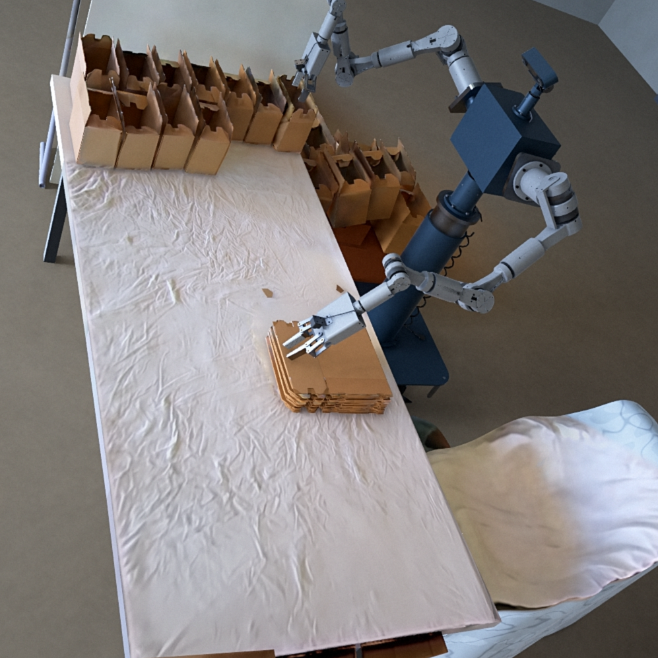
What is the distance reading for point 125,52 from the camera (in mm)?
2422

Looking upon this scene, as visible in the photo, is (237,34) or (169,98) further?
(237,34)

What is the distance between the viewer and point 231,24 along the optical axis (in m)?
2.741

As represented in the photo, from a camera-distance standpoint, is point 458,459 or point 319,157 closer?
point 458,459

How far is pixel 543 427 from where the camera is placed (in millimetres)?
2378

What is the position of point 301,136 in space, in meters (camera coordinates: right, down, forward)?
(-0.097, -0.677, 2.685)

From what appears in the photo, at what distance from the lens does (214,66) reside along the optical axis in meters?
2.536

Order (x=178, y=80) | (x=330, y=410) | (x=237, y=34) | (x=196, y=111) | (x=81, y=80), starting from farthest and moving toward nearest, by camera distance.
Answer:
(x=237, y=34), (x=178, y=80), (x=196, y=111), (x=81, y=80), (x=330, y=410)

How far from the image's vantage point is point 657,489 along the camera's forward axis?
2.246 meters

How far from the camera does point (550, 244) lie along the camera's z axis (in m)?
2.097

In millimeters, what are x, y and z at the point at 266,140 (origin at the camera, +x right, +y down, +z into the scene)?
(-218, -660, 2684)

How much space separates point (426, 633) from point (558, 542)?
2.614 ft

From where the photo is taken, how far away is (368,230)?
3002mm

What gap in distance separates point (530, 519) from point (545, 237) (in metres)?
0.873

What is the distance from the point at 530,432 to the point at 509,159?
2.749 ft

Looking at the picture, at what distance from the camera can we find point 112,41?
7.879ft

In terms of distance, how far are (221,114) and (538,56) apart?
0.984 meters
